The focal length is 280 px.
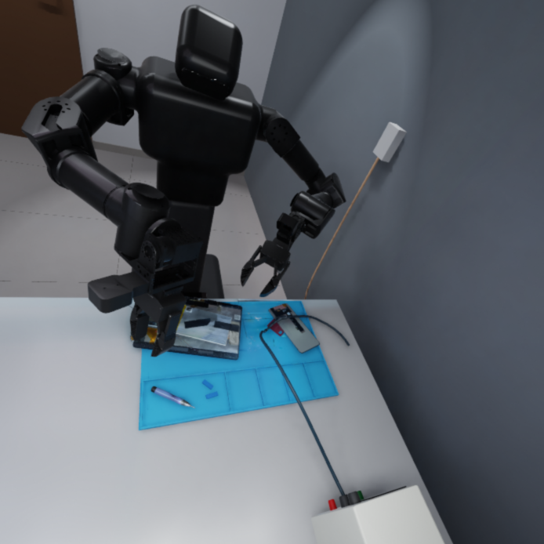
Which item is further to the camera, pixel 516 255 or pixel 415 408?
pixel 415 408

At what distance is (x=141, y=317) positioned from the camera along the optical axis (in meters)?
0.56

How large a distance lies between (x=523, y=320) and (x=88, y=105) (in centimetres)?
115.6

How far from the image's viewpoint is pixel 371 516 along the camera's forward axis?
0.39 meters

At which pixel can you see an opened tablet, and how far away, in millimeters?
[223,353], 665 millimeters

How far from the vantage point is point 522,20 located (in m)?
0.75

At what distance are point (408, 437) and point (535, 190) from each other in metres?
0.88

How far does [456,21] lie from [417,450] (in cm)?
143.2

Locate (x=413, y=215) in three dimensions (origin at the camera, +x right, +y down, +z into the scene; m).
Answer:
(0.519, -0.207, 1.034)

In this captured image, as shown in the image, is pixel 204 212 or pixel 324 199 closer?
pixel 324 199

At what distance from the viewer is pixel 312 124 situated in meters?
1.77

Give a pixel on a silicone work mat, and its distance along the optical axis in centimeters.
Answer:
[183, 380], 60.0 centimeters

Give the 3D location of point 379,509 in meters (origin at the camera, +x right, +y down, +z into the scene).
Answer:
(0.158, 0.350, 0.398)

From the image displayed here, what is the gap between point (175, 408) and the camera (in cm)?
55.6

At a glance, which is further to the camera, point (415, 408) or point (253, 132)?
point (415, 408)

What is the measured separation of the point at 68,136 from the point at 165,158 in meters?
0.37

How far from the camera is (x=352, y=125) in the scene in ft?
4.58

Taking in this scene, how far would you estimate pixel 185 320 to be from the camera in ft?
2.27

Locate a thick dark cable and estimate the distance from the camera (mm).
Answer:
[307, 316], 823 mm

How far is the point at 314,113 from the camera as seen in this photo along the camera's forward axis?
5.725 feet
